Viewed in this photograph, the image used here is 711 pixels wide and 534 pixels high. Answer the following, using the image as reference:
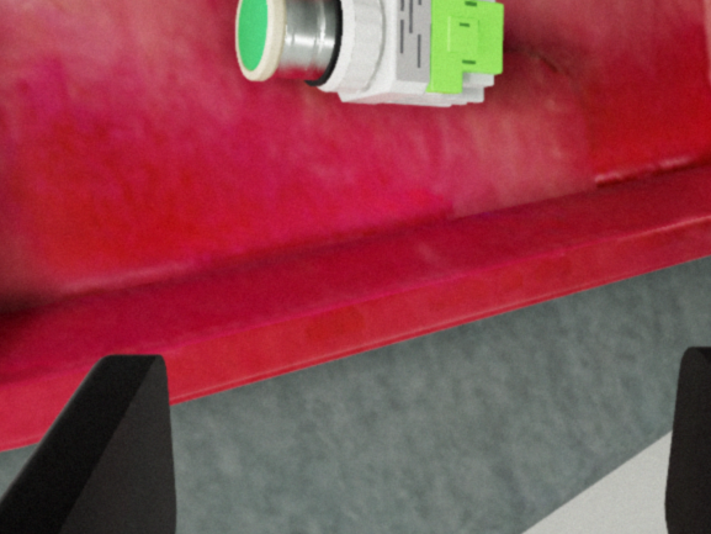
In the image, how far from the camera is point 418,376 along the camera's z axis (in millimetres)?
263

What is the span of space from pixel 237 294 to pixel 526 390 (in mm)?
111

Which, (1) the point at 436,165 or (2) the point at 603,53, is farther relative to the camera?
(2) the point at 603,53

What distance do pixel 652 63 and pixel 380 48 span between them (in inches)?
4.85

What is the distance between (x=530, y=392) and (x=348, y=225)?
0.087 m

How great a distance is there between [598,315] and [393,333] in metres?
0.100

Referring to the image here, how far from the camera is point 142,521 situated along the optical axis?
0.260 ft

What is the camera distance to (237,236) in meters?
0.229

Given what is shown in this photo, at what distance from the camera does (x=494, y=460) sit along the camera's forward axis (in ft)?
0.914

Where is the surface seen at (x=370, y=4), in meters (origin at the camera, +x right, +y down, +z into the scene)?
(0.004, -0.063, 0.211)

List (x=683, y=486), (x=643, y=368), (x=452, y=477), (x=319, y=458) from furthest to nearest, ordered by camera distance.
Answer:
(x=643, y=368), (x=452, y=477), (x=319, y=458), (x=683, y=486)

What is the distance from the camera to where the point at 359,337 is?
0.220m

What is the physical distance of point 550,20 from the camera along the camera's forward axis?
272 mm

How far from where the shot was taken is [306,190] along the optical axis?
0.780 feet

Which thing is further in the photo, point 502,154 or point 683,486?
point 502,154

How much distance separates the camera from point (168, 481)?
0.090 meters

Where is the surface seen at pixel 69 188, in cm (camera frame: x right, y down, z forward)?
(-6.7, -1.9, 20.9)

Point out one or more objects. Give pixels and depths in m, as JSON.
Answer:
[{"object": "white switch", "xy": [438, 64], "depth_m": 0.218}]
